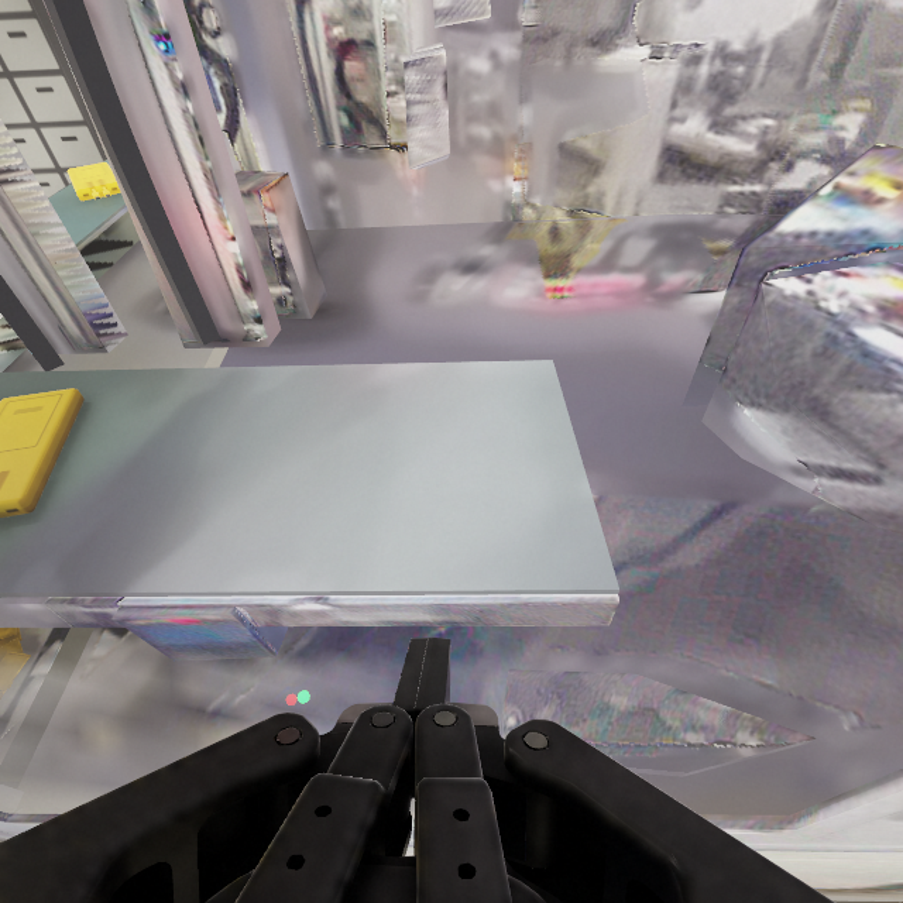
From the hand's current position, the spot at pixel 883,804 is to the right.
In its own frame, the gripper should go toward the spot at pixel 824,819 by 0.230 m right and 0.178 m down.
The TCP reaches the spot at pixel 837,828 after a tool-frame translation of 0.255 m right, 0.204 m down and 0.184 m forward.
Depth-wise, along the approach, the spot at pixel 883,804 lies in front of the fingers by 0.132 m.
Ignoring sideways offset, the spot at pixel 824,819 is ahead of the fingertips along the gripper's pointing direction by 0.161 m.
